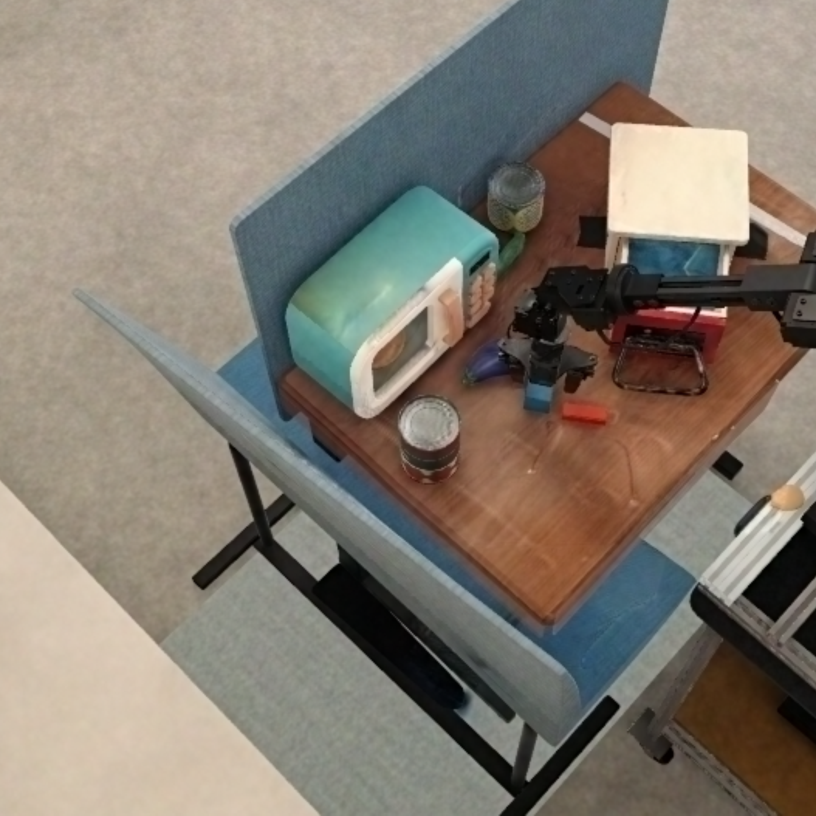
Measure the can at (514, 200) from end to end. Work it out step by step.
Physical size ≈ 8.4 cm
Opposite edges: (513, 233), (517, 161)
Size in the image = √((517 − 513)² + (233 − 161)²) = 72 px
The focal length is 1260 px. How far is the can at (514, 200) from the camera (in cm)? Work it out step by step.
Distance from the camera = focal length × physical size ÷ size in the image = 1260 × 8.4 ÷ 72 = 147.0 cm
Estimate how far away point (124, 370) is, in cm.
216.9
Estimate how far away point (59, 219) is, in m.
2.326
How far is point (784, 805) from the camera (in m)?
1.644
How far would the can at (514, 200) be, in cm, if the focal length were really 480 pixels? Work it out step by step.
Distance from the camera = focal length × physical size ÷ size in the image = 480 × 8.4 ÷ 72 = 56.0 cm
